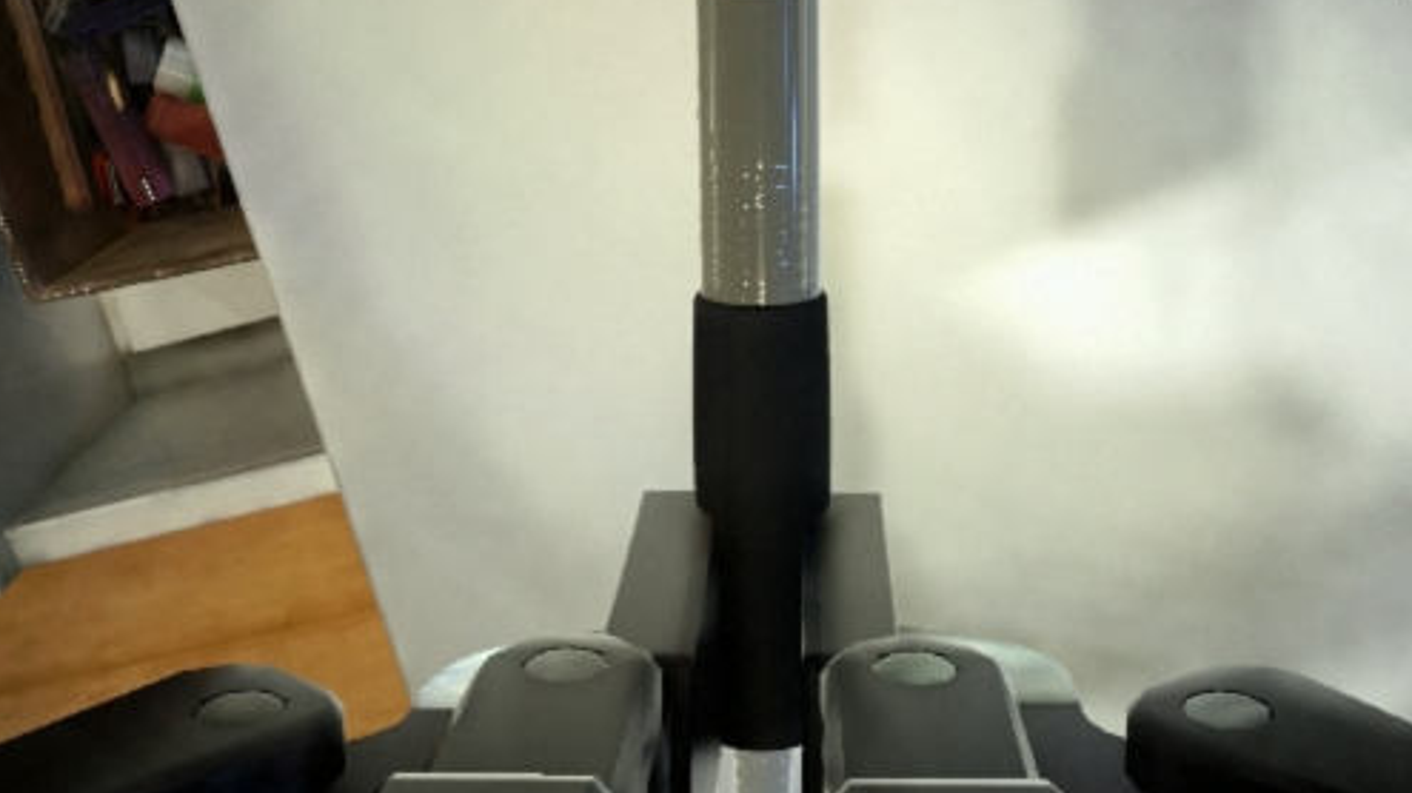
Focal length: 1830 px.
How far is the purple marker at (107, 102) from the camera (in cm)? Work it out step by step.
Physical size ≈ 4.6 cm
Opposite edges: (82, 51), (156, 199)
Size in pixels = sqrt((156 - 82)^2 + (199 - 51)^2) = 165 px
Depth = focal length * physical size / size in pixels = 1830 * 4.6 / 165 = 51.0 cm
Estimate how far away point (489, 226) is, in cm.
21.9
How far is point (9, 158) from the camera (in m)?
0.518
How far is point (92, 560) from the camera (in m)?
1.024
